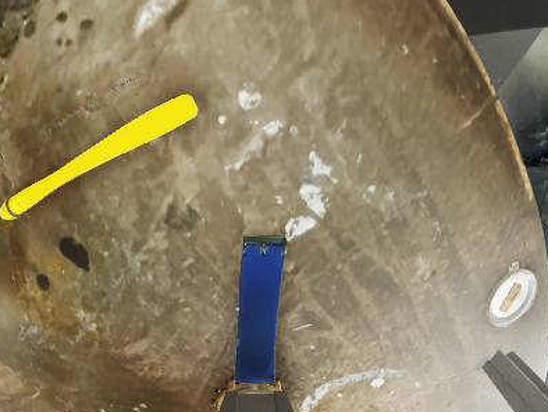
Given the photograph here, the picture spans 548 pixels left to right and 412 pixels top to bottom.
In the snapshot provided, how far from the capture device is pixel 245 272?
0.478 feet

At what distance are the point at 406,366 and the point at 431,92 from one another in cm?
14.0

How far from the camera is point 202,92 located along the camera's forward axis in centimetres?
12.6

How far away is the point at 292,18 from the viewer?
0.391ft

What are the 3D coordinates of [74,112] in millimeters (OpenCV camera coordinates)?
(-78, -37, 123)

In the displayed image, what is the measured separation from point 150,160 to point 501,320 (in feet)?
0.65

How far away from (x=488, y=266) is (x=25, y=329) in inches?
9.66

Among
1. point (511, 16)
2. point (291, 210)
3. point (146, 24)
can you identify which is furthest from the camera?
point (511, 16)

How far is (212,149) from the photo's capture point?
13.3cm

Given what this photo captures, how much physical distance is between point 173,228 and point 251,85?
6.5 centimetres

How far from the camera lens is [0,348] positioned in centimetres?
15.7

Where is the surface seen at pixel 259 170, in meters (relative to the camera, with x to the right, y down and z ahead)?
(-0.006, -0.014, 0.137)

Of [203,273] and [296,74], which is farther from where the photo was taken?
[203,273]

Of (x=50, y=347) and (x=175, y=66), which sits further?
(x=50, y=347)

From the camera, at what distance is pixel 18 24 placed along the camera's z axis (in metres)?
0.11

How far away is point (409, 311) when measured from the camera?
6.42 inches

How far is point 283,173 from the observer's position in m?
0.14
